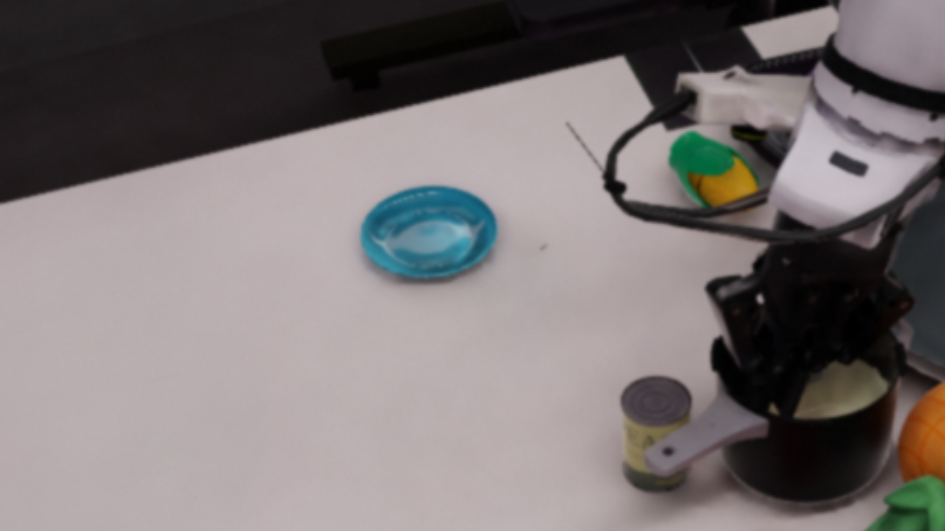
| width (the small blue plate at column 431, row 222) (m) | 0.1 |
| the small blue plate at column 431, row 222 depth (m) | 1.5 |
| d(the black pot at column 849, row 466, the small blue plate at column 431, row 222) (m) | 0.4 |
